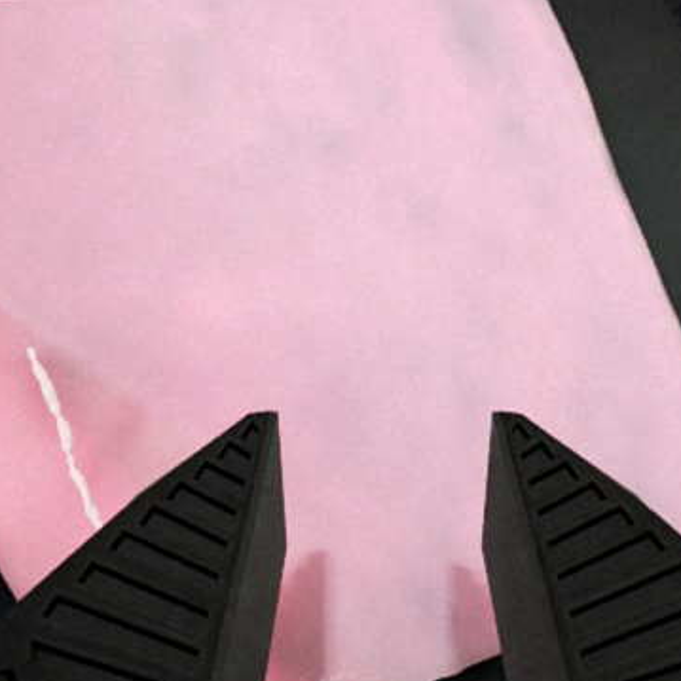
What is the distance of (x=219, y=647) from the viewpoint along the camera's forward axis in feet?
0.263

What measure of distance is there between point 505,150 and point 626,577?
8.17 inches

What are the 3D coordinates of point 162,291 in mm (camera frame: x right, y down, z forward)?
(-52, -16, 222)

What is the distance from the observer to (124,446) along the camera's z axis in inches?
8.05

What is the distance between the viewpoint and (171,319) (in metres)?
0.218

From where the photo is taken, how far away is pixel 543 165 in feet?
0.876

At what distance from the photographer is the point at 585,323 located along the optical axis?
0.843 feet

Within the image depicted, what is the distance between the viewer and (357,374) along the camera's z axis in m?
0.235

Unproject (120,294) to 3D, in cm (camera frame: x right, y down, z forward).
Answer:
(-6.2, -1.5, 21.5)

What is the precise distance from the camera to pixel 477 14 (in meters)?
0.276

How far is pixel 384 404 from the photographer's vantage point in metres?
0.235

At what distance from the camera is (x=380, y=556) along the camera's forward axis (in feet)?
0.721

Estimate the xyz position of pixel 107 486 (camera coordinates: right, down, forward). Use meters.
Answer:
(-0.061, 0.037, 0.205)

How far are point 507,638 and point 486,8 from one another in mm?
247
